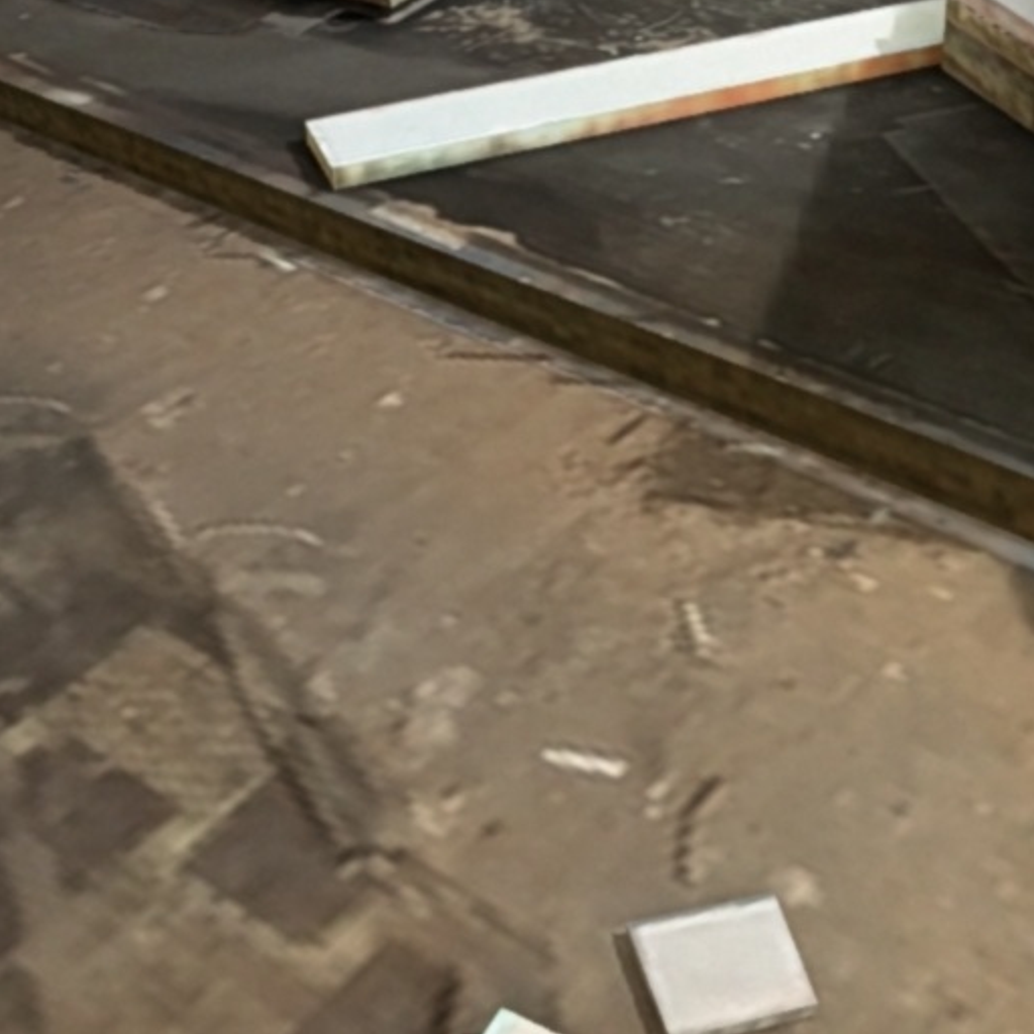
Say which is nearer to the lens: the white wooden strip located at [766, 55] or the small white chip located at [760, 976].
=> the small white chip
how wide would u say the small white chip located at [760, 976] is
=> 2.3 cm
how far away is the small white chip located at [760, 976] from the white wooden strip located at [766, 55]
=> 27.9 cm
